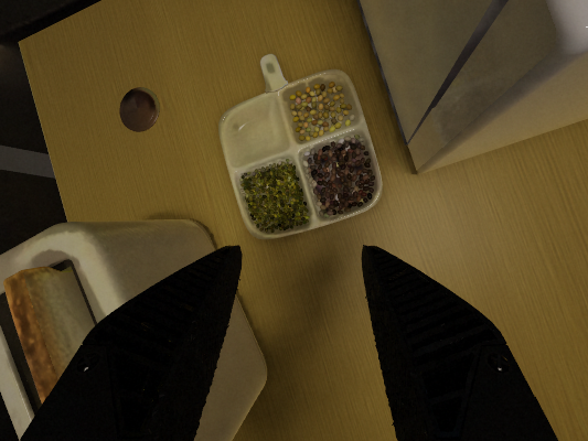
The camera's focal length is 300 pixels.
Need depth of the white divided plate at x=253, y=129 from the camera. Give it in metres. 0.366
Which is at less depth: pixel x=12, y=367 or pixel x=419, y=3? pixel x=419, y=3
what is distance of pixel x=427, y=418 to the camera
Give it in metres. 0.059
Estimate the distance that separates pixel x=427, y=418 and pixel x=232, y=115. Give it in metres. 0.357
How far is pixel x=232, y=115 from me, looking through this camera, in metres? 0.358
